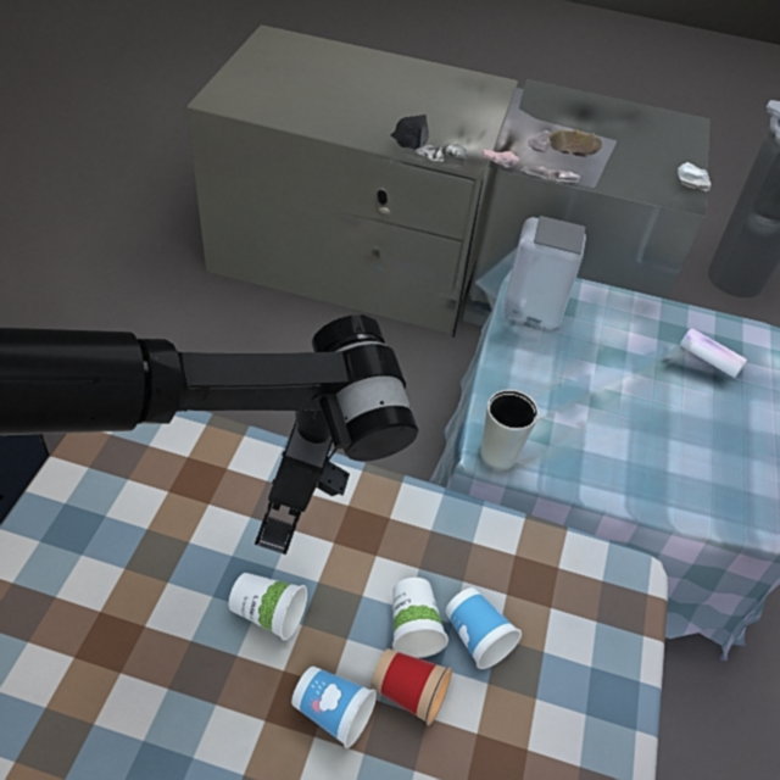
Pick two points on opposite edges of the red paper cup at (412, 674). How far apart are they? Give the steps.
True size ≈ 5.9 cm
Edge pixels: (401, 706), (418, 658)
Size in pixels = sqrt((418 - 401)^2 + (706 - 658)^2) = 51 px
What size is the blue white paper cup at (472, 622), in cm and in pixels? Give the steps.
True size ≈ 10.1 cm
Edge pixels: (450, 600), (505, 655)
Size in pixels = sqrt((505 - 450)^2 + (655 - 600)^2) = 78 px
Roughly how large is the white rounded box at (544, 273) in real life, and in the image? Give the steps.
True size ≈ 21.4 cm
Edge pixels: (531, 327), (558, 220)
Size in pixels = sqrt((558 - 531)^2 + (327 - 220)^2) = 110 px
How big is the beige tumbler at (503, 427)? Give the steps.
True size ≈ 13.8 cm
Edge pixels: (486, 464), (521, 392)
Size in pixels = sqrt((521 - 486)^2 + (464 - 392)^2) = 80 px
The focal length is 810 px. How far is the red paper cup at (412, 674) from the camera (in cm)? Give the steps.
Distance from the camera = focal length * true size / size in pixels = 810 * 5.9 / 51 = 93.7 cm
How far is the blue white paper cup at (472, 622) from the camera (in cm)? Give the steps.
Distance from the camera = focal length * true size / size in pixels = 810 * 10.1 / 78 = 104.9 cm
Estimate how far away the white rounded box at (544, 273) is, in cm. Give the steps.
Distance from the camera = focal length * true size / size in pixels = 810 * 21.4 / 110 = 157.6 cm
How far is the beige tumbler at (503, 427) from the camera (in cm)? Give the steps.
Distance from the camera = focal length * true size / size in pixels = 810 * 13.8 / 80 = 139.7 cm
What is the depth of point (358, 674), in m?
1.026
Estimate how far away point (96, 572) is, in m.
1.087
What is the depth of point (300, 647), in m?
1.042
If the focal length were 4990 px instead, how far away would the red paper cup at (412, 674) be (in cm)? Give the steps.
Distance from the camera = focal length * true size / size in pixels = 4990 * 5.9 / 51 = 577.3 cm
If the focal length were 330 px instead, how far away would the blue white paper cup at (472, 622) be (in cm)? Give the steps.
Distance from the camera = focal length * true size / size in pixels = 330 * 10.1 / 78 = 42.7 cm
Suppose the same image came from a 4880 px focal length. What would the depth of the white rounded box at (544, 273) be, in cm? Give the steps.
Distance from the camera = focal length * true size / size in pixels = 4880 * 21.4 / 110 = 949.4 cm
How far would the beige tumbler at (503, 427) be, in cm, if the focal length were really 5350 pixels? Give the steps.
Distance from the camera = focal length * true size / size in pixels = 5350 * 13.8 / 80 = 922.9 cm
